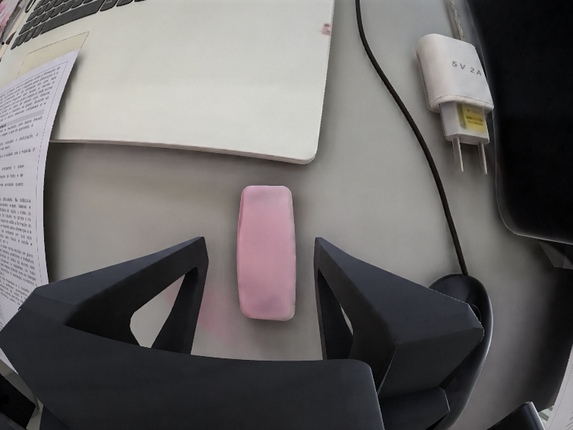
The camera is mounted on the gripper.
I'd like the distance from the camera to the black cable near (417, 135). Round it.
Roughly 13 centimetres from the viewpoint.

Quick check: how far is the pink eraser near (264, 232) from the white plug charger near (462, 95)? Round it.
About 13 centimetres.

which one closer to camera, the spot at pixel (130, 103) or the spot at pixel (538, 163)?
The spot at pixel (538, 163), it seems.

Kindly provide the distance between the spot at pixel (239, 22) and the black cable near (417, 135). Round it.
Roughly 12 centimetres.

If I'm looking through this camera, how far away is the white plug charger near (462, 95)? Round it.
It's about 11 centimetres away.

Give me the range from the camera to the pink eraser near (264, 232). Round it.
Roughly 11 centimetres.

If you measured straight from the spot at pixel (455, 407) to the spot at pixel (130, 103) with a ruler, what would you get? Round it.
Somewhere around 24 centimetres.

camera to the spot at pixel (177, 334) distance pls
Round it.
I'd estimate 8 centimetres.

